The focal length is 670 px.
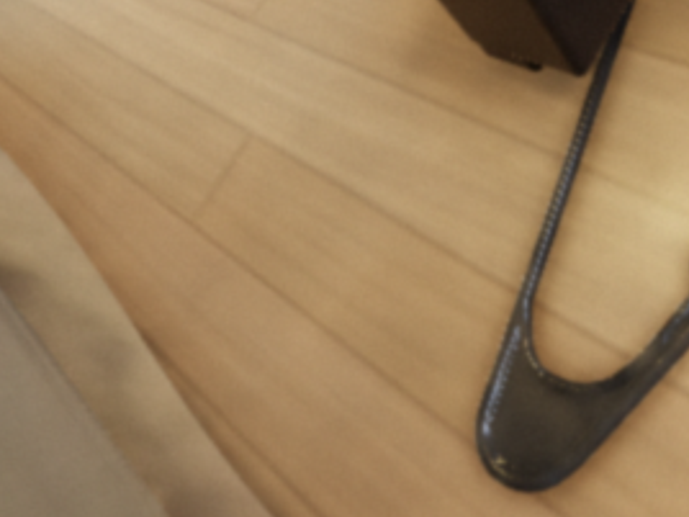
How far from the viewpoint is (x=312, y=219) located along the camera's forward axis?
0.340 metres

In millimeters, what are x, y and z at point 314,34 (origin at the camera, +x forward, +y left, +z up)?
(383, 14, 125)

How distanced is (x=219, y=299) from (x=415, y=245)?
110 millimetres

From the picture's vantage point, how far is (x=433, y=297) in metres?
0.284

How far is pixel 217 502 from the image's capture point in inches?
10.77

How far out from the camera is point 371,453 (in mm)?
280

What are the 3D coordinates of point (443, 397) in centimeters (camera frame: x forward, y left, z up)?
(26.7, -4.0, -5.4)

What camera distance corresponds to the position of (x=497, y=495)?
242 millimetres

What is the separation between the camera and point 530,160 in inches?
10.76

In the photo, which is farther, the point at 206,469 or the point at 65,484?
the point at 206,469

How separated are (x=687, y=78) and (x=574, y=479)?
0.158 m

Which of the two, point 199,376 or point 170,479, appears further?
point 199,376

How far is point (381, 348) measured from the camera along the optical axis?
0.959 ft

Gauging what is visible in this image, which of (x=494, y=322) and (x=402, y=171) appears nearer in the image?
(x=494, y=322)

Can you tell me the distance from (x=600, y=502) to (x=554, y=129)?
5.75 inches

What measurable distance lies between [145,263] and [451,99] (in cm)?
19.1

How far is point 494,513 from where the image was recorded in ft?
0.791
